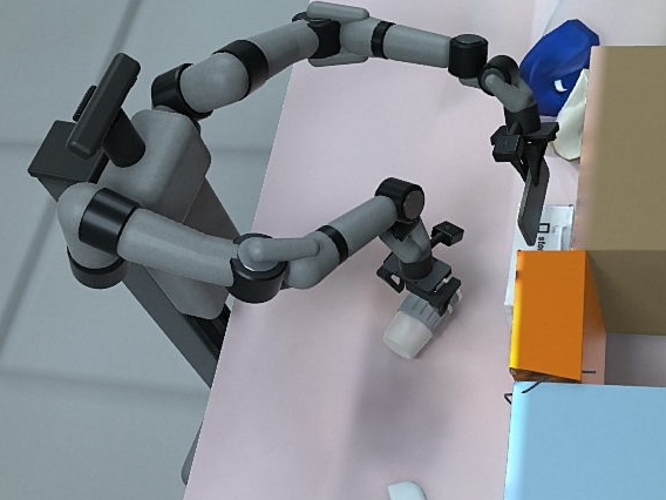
**Question:** Checking: how far is the orange shoe box at (572, 322) from the smartphone at (530, 217)? Roughly is fine.
**Answer:** 0.3 m.

**Question:** depth from camera for the surface at (149, 102)
Roughly is fine.
**Answer:** 3.5 m.

**Question:** Find the depth of the smartphone at (530, 217). Roughly is fine.
**Answer:** 1.9 m.

**Question:** Does the surface at (229, 17) appear closer to the camera than the surface at (421, 245) in this picture? Answer yes or no.
**Answer:** No.

